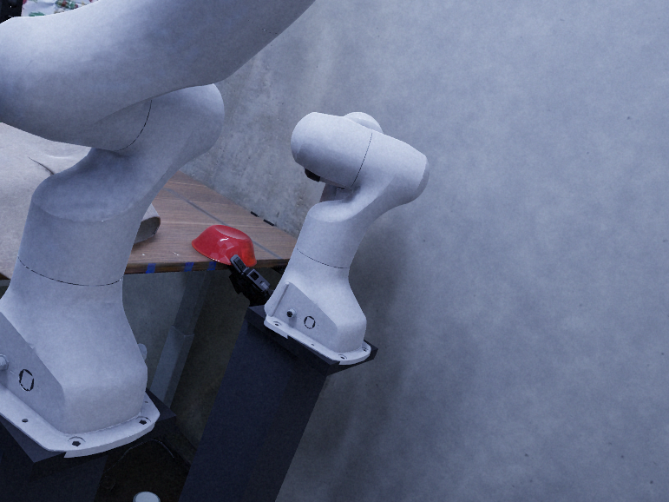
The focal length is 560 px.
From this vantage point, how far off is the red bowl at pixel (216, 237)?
~4.2 feet
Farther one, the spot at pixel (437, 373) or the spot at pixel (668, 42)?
The spot at pixel (437, 373)
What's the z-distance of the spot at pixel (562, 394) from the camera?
~4.2 feet
